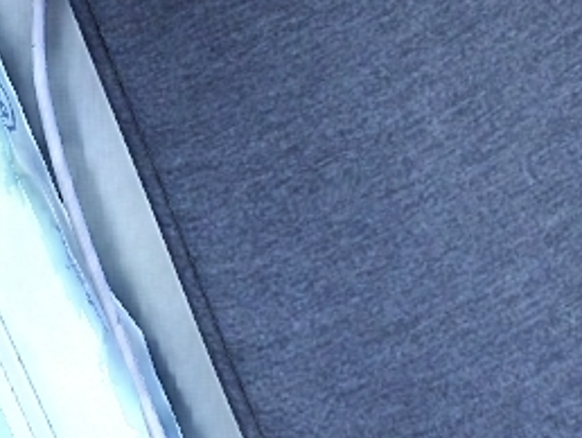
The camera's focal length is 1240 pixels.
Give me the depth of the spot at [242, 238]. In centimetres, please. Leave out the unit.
31.2
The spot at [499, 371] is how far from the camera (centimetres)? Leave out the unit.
30.3
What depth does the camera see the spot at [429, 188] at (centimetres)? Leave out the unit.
30.6
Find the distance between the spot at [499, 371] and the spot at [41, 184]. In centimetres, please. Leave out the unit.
12.5
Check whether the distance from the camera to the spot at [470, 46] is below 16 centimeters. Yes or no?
no
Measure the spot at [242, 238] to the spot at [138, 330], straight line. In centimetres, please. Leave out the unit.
4.0
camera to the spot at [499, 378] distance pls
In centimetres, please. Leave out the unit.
30.3
